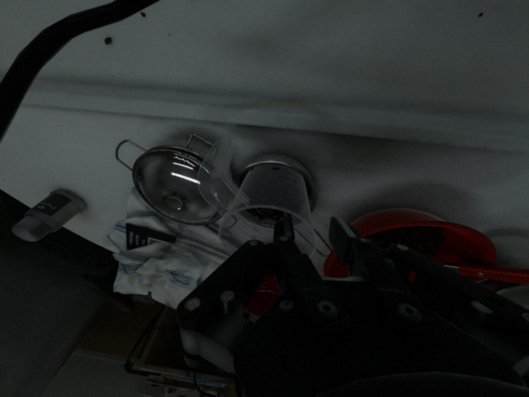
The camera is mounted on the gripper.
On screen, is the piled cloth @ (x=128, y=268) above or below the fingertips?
below

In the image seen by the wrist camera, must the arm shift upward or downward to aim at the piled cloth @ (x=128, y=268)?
down

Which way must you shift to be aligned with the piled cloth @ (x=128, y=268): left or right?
left

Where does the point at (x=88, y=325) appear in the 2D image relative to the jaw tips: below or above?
below

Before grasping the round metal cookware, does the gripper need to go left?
yes

